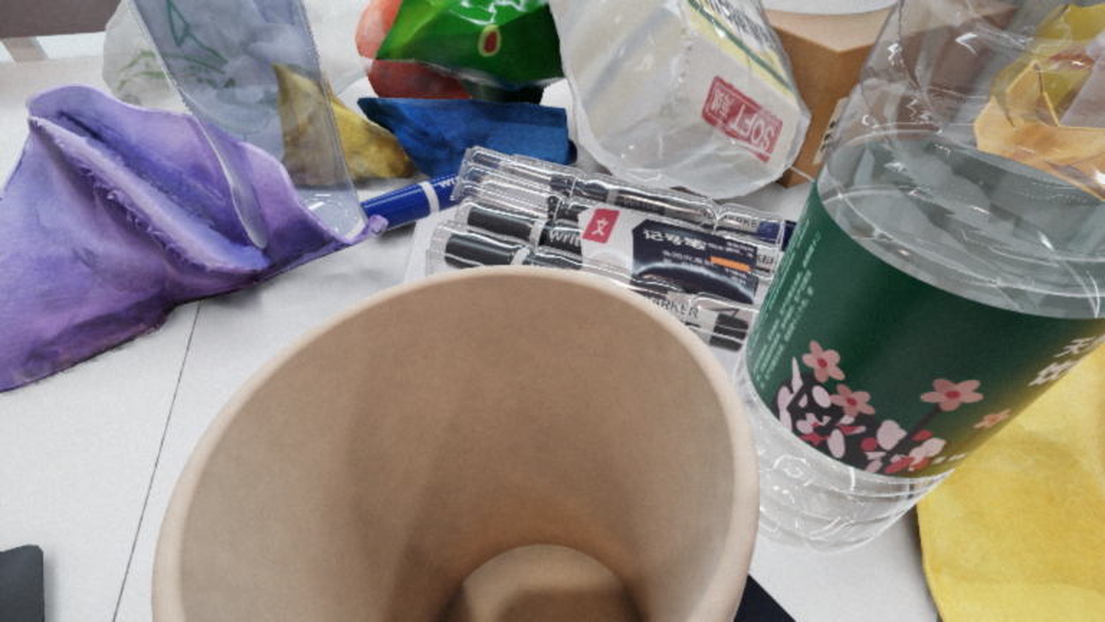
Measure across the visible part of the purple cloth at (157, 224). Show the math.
Actual size ~ 10.4 cm
Opposite edges: (100, 89), (191, 302)
Apparent size = sqrt((191 - 100)**2 + (302 - 89)**2) = 232 px
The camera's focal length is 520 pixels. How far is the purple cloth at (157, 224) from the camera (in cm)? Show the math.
Distance = focal length * actual size / apparent size = 520 * 10.4 / 232 = 23.3 cm
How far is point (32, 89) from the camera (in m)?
0.414
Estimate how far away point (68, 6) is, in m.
0.433
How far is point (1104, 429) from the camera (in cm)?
16.9
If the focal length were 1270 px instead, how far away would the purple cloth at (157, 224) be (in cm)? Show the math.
Distance = focal length * actual size / apparent size = 1270 * 10.4 / 232 = 56.9 cm
